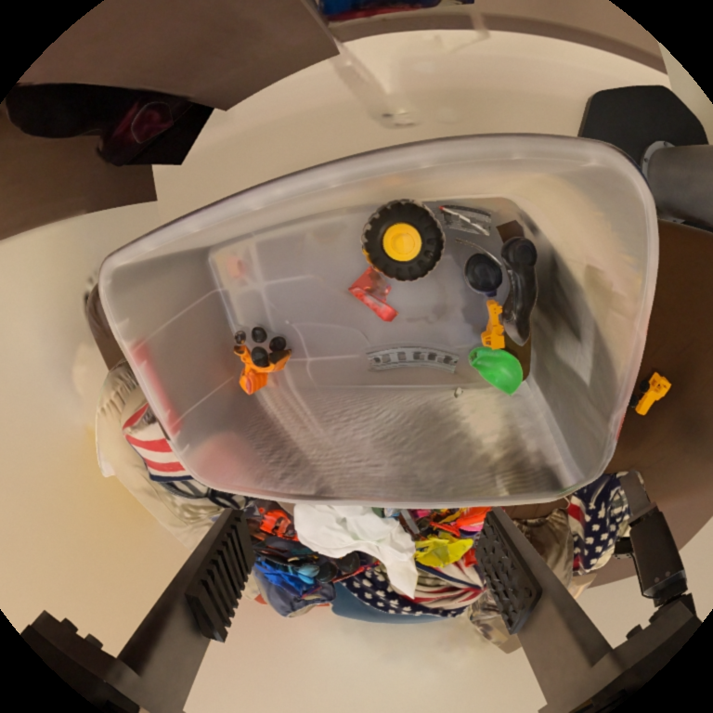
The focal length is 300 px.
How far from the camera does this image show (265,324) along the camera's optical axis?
0.40 metres

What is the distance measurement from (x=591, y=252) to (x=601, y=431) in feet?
0.47

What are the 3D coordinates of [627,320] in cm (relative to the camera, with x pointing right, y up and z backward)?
(18.3, 2.4, -14.5)

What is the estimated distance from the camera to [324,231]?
0.33m

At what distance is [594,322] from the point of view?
0.614 ft

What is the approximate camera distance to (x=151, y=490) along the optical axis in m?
0.42

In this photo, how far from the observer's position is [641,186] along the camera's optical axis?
97mm

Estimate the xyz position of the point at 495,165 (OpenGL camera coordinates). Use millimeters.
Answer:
(85, 116, -144)

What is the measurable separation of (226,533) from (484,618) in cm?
107.6

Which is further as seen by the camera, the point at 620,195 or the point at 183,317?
the point at 183,317

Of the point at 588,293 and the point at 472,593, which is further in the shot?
the point at 472,593

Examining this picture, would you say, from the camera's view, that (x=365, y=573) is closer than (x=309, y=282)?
No

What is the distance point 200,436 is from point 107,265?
23.0 cm

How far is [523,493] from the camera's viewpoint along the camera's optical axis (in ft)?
0.76

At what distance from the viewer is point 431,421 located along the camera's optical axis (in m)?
0.34

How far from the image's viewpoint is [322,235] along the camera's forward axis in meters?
0.33

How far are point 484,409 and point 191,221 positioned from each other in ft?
1.16
